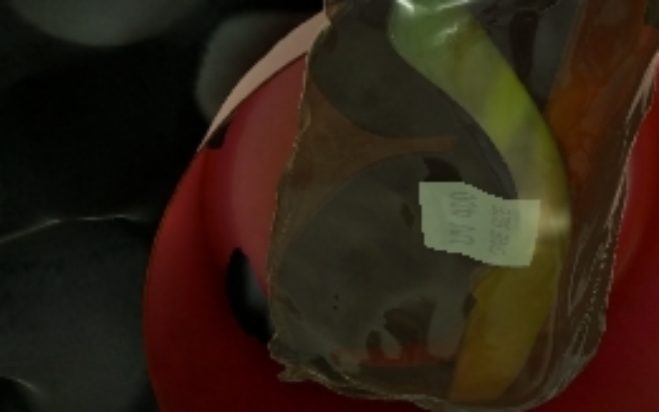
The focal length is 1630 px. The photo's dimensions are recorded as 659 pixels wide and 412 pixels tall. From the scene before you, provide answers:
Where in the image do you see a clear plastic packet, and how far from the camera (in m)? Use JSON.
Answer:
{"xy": [491, 125], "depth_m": 0.251}

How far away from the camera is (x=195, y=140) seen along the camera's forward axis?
31.5cm

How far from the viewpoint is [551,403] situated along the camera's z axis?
0.342 meters

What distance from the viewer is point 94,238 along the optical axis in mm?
344

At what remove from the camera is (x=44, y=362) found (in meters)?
0.342

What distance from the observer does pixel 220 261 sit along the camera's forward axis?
0.334 metres

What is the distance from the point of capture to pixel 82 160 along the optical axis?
1.027 feet
